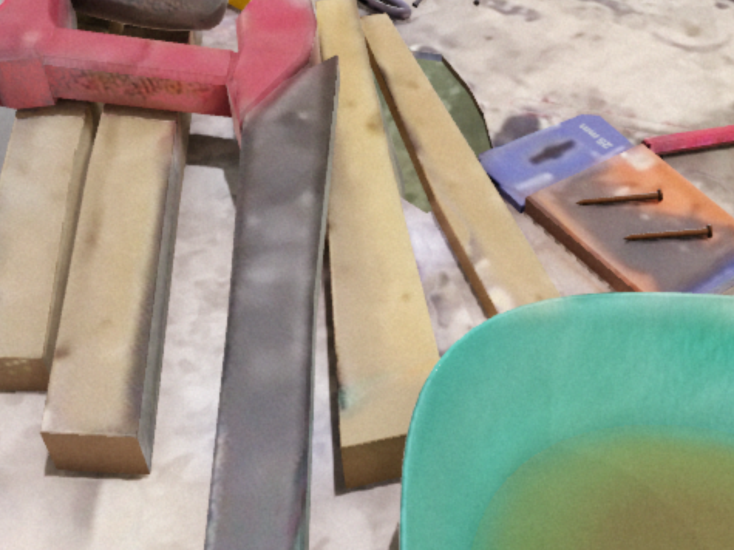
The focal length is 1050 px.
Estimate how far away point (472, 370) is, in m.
0.31
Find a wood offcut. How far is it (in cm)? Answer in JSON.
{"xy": [91, 348], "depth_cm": 34.0}
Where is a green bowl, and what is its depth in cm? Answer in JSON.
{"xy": [574, 532], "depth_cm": 31.3}
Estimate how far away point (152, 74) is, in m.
0.41
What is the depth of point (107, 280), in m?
0.36
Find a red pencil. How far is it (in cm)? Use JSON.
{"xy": [702, 136], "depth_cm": 46.8}
